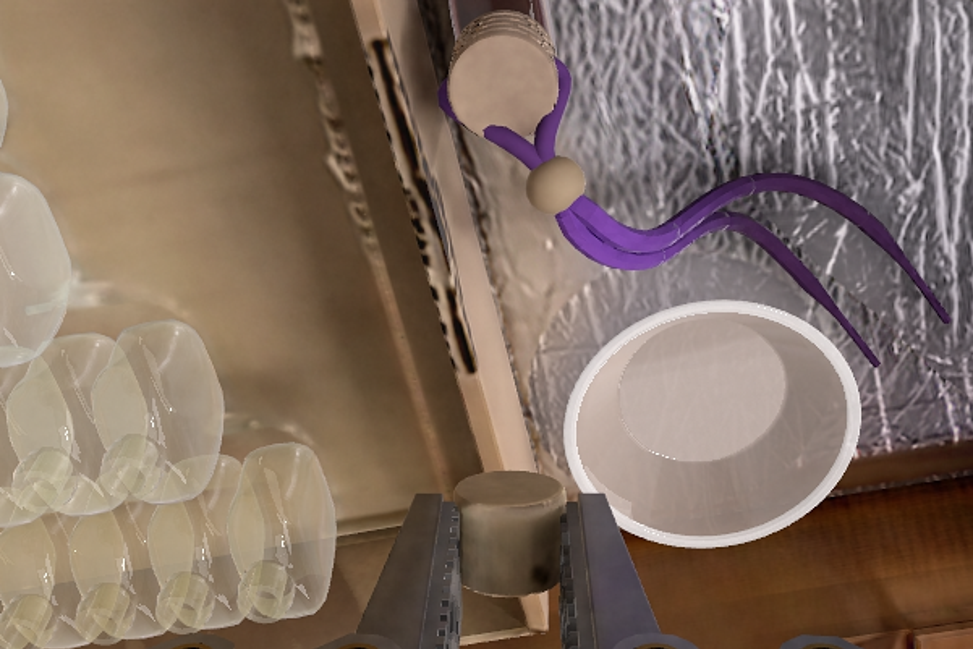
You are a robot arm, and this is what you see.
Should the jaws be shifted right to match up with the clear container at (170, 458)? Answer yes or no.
no
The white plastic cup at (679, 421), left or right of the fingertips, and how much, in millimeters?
42 right
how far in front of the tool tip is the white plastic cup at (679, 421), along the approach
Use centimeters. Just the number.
10.1
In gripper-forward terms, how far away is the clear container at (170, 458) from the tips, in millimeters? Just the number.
60
